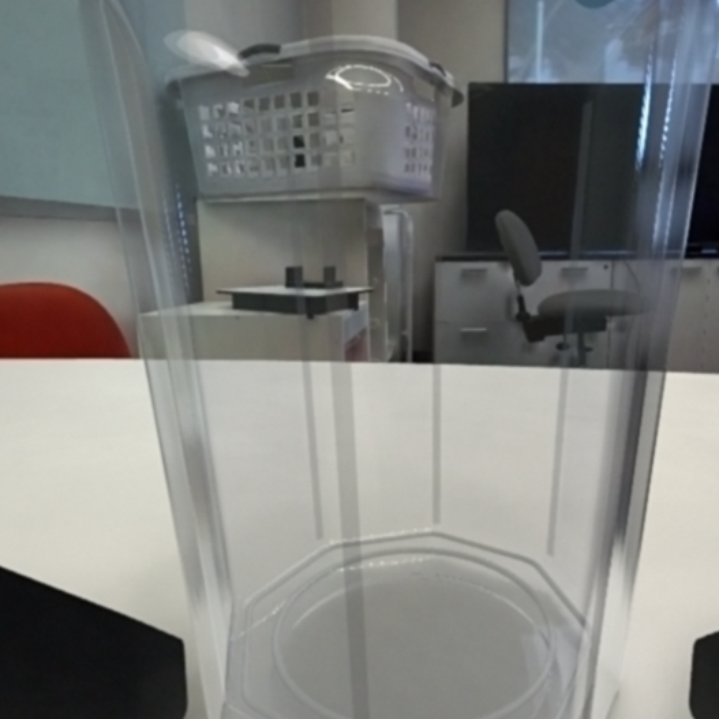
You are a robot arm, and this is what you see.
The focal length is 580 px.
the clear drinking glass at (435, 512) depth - 6.0 cm
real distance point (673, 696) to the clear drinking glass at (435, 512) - 6.8 cm
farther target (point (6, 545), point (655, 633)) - point (6, 545)
